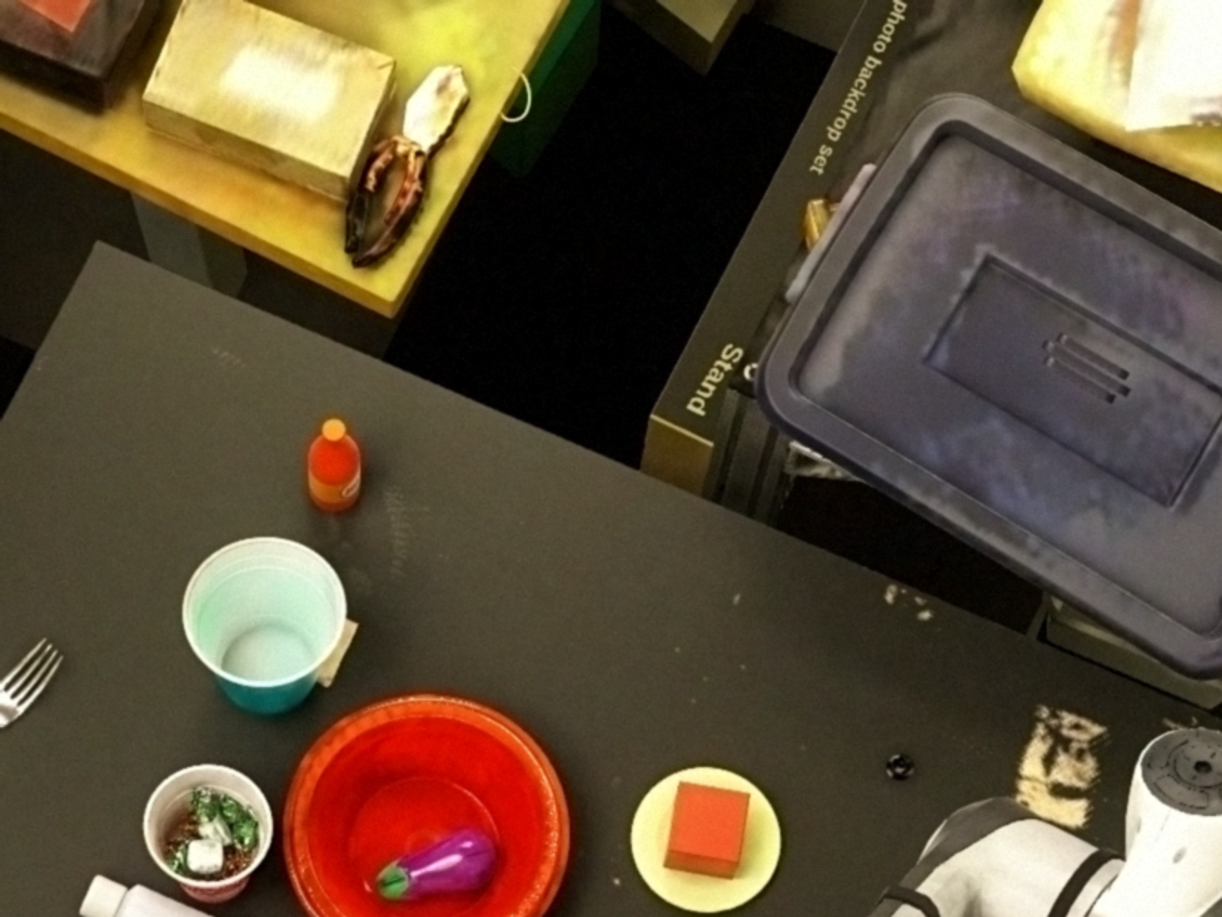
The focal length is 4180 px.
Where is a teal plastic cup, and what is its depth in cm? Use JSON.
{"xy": [264, 598], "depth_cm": 268.3}
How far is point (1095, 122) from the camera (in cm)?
271.6
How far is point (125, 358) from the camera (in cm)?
277.6
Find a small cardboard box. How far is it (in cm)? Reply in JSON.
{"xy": [269, 77], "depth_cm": 278.2}
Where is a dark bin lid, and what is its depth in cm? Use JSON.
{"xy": [995, 408], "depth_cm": 269.6}
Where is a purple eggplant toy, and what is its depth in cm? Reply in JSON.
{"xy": [473, 865], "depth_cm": 264.0}
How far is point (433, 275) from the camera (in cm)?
358.1
